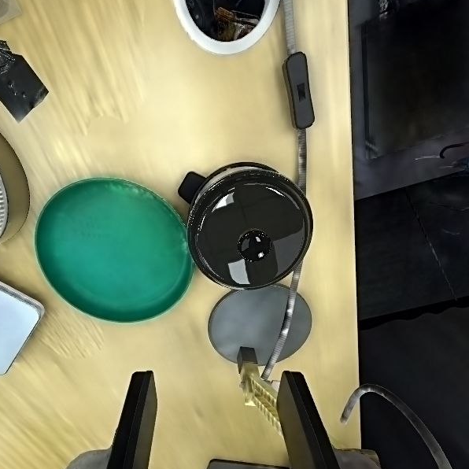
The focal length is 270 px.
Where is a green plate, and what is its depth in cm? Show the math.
Position in the image: (142, 241)
Endpoints: (96, 178), (129, 322)
Apparent span = √((129 - 96)² + (322 - 178)²) = 148 px
True span ≈ 18.5 cm
Depth = focal length × true span / apparent span = 270 × 18.5 / 148 = 33.8 cm
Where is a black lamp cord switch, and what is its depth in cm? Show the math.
Position in the image: (297, 75)
Endpoints: (285, 83), (309, 80)
Apparent span = √((309 - 285)² + (83 - 80)²) = 24 px
True span ≈ 2.1 cm
Depth = focal length × true span / apparent span = 270 × 2.1 / 24 = 23.6 cm
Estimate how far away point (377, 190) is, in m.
1.031
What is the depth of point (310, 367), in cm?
43.0
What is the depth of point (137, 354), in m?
0.413
